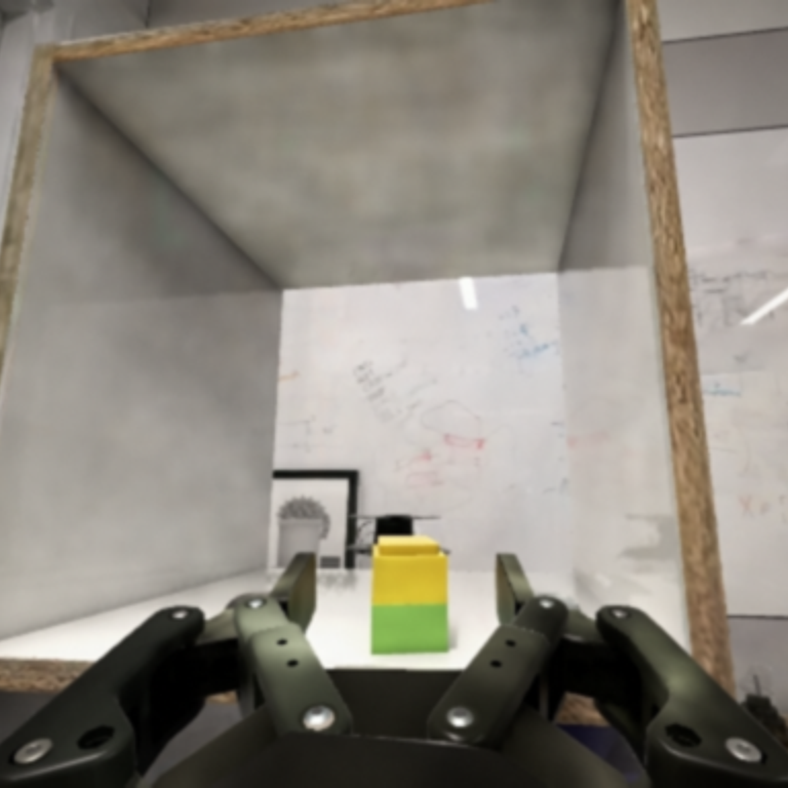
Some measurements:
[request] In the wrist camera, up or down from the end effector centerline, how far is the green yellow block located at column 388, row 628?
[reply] down by 31 millimetres
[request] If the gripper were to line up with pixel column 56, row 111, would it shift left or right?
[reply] left
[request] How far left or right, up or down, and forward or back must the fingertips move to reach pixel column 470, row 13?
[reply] right by 28 millimetres, up by 242 millimetres and forward by 67 millimetres
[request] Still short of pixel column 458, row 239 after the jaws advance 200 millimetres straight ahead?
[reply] yep
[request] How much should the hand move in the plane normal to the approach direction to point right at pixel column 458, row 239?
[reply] right by 37 millimetres and up by 182 millimetres
